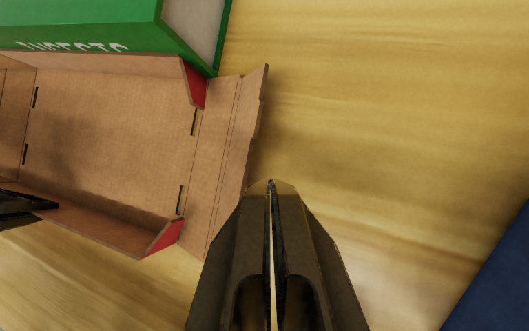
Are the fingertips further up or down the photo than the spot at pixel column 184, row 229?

Up

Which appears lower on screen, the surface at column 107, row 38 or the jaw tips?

The jaw tips

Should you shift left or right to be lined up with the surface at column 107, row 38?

Left

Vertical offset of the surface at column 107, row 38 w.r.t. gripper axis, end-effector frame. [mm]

64 millimetres up

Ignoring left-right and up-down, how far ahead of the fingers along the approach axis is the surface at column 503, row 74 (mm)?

About 42 millimetres

